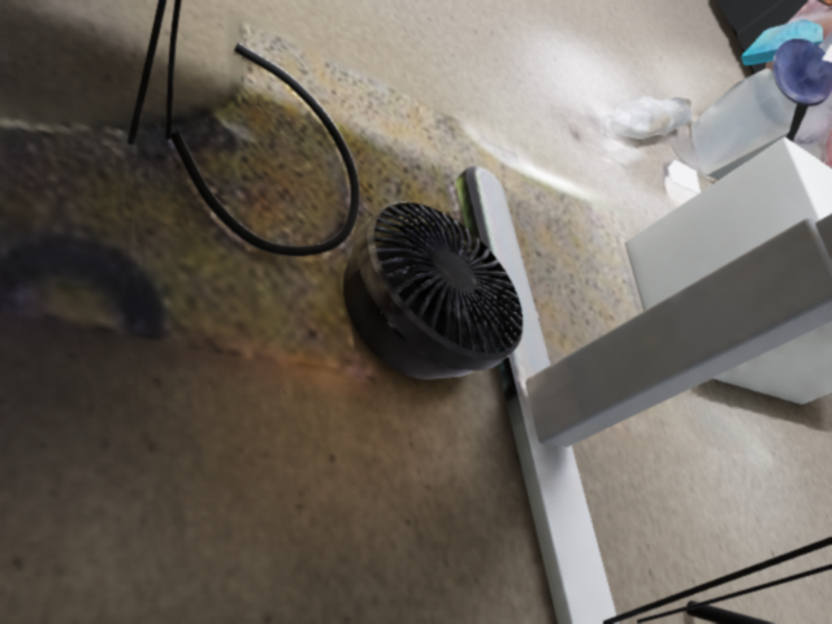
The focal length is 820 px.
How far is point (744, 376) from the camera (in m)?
1.31
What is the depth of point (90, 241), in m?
0.71
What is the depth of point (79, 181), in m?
0.73
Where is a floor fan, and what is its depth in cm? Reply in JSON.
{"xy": [402, 278], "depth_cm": 85.8}
